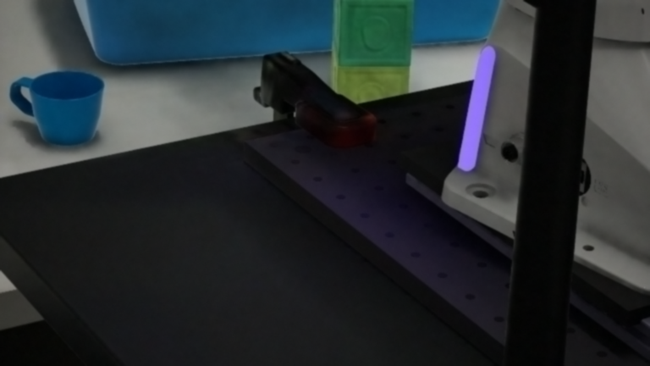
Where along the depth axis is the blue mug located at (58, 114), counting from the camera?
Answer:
1.41 m
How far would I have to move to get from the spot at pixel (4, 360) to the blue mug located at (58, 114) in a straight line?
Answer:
1.21 m
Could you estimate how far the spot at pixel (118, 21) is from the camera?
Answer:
1.54 m
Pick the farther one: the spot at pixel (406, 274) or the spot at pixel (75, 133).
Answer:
the spot at pixel (75, 133)
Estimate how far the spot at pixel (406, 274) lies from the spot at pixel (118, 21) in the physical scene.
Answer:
0.59 m
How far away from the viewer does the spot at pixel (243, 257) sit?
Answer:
1.05 m
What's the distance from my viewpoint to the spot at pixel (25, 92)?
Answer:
1.52 m
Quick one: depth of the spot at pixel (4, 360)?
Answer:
2.57 m
